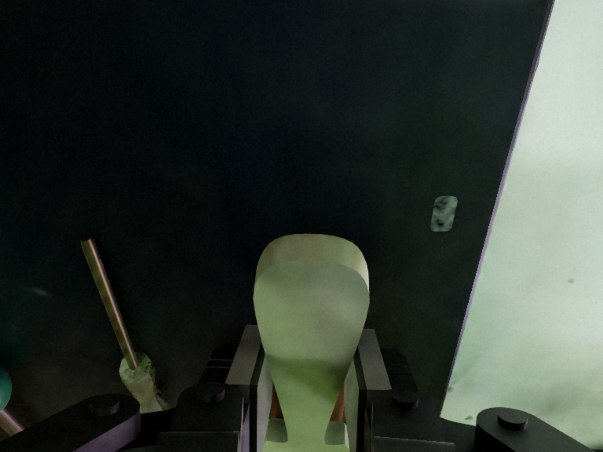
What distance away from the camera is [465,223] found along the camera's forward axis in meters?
0.141

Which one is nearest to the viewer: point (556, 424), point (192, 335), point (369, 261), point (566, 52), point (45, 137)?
point (45, 137)

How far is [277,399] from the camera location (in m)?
0.191

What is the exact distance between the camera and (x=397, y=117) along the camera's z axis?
0.119m

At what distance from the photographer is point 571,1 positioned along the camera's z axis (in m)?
0.200

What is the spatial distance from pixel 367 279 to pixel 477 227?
3.8cm

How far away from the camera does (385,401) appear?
115 millimetres

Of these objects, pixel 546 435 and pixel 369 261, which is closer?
pixel 546 435

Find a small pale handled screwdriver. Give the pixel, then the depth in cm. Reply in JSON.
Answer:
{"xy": [131, 376], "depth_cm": 18.7}

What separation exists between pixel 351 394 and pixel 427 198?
0.047m

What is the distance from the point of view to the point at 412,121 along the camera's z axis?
119 mm

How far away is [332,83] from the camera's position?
113 mm

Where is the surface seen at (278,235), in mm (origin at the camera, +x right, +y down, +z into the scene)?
(-6, 2, 147)

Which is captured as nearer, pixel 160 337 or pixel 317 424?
pixel 317 424

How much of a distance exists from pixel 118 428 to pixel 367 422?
4.6 centimetres

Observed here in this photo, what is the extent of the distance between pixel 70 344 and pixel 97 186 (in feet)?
0.247

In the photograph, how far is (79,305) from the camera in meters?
0.173

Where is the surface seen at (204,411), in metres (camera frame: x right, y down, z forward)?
(-0.017, 0.033, 0.109)
